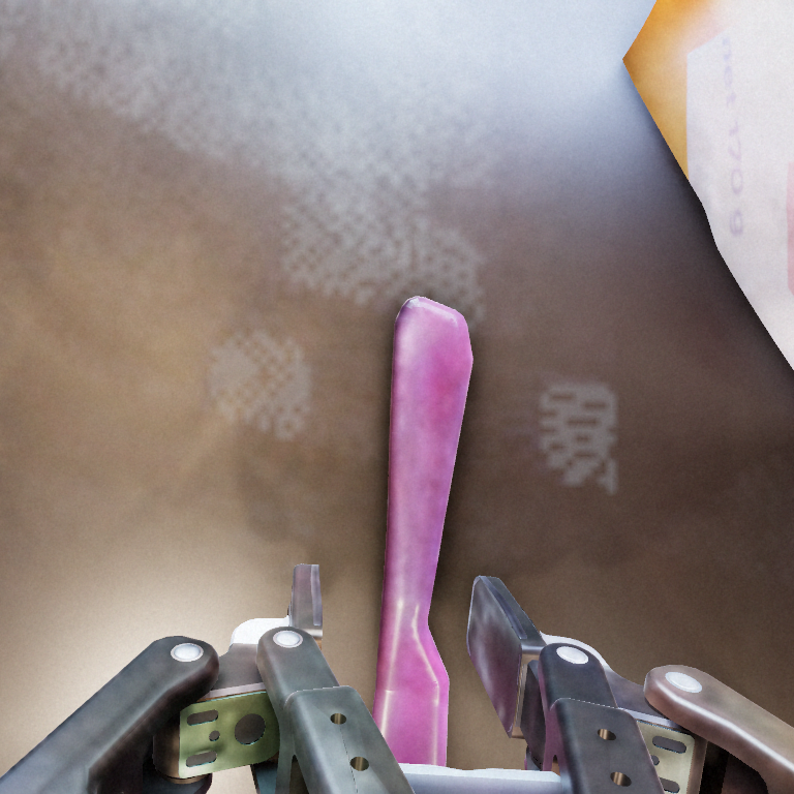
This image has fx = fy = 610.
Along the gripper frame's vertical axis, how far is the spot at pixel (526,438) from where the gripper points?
It's 0.040 metres up.
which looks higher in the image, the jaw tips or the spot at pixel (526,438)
In the image, the spot at pixel (526,438) appears higher than the jaw tips.
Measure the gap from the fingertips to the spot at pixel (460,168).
The gap is 0.128 metres.
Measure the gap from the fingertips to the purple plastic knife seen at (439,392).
The gap is 0.058 metres.
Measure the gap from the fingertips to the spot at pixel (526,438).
The gap is 0.061 metres.
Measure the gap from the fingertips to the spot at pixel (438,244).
The gap is 0.104 metres.
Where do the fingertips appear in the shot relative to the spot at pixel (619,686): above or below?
The fingertips appear above the spot at pixel (619,686) in the shot.
